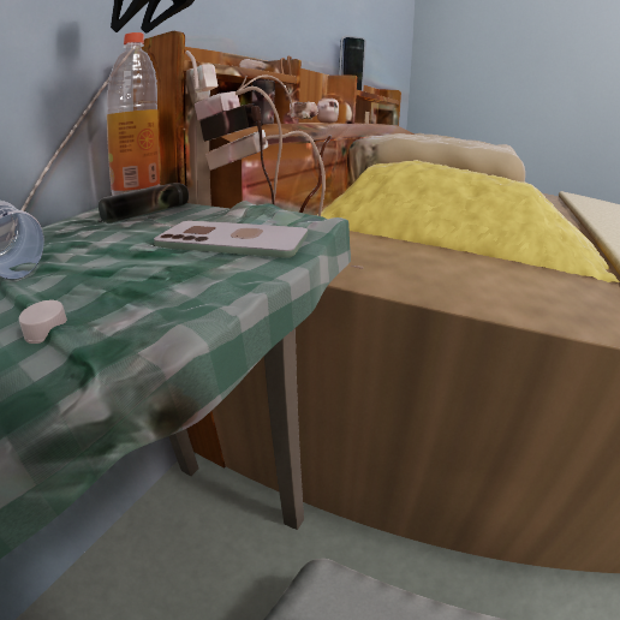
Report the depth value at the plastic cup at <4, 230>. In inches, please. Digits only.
14

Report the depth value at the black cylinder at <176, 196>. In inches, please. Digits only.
21

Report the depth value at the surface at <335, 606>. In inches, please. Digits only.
18

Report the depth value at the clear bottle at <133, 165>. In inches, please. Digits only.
20

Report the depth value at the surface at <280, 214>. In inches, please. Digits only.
19

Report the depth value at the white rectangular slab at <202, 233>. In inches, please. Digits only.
16

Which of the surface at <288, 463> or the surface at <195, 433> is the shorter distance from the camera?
surface at <288, 463>

